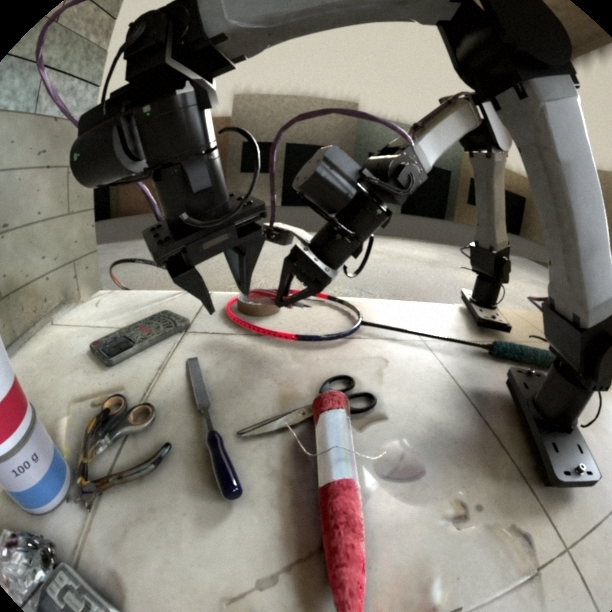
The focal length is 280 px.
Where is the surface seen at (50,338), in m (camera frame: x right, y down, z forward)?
(-0.449, 0.048, 0.352)

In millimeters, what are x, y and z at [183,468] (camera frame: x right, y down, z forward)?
(-107, 138, 200)

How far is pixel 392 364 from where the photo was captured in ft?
1.253

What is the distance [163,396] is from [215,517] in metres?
0.161

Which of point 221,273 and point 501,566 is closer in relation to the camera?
point 501,566

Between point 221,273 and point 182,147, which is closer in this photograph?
point 182,147

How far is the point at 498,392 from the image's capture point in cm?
32.1

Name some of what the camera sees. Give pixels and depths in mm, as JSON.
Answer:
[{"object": "metal file", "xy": [229, 491], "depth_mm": 171}, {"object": "grey phone", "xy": [146, 329], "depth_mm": 394}, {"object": "black handled scissors", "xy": [301, 412], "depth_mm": 277}]

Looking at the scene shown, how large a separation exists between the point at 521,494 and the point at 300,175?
430 mm

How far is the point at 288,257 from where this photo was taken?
0.378 m

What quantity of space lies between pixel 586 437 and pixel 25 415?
0.600 meters

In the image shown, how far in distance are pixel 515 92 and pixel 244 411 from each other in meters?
0.368

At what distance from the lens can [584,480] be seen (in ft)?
0.428

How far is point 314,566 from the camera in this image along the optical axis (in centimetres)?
13.4

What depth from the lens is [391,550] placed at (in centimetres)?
14.3

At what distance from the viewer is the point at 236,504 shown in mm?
177

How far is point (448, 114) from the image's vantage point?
0.324 m

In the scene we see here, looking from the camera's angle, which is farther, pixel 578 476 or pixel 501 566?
pixel 578 476
